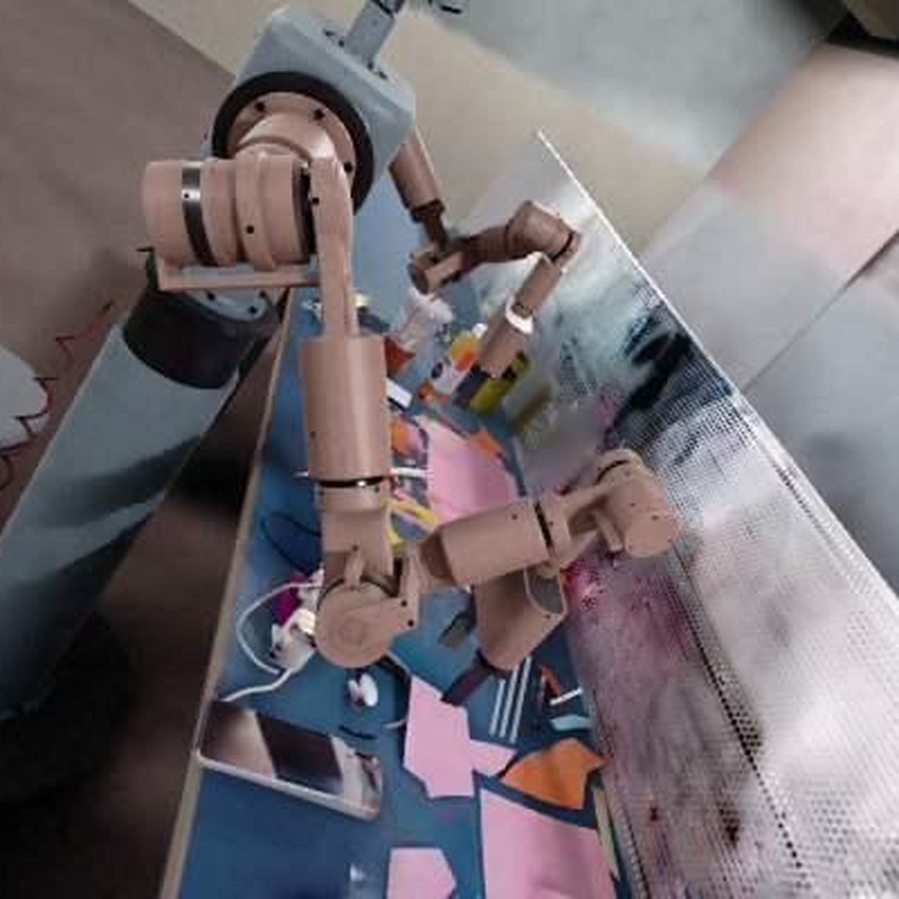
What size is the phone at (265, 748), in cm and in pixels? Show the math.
Actual size ≈ 15.8 cm
Opposite edges: (200, 729), (343, 771)
Apparent size = √((343 - 200)² + (771 - 729)²) = 149 px
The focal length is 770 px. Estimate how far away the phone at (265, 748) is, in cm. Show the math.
Distance from the camera = focal length × actual size / apparent size = 770 × 15.8 / 149 = 81.7 cm
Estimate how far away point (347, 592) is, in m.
0.629
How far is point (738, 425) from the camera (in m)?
1.278
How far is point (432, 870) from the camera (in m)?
0.839
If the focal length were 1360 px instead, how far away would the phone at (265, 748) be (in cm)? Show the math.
Distance from the camera = focal length × actual size / apparent size = 1360 × 15.8 / 149 = 144.2 cm
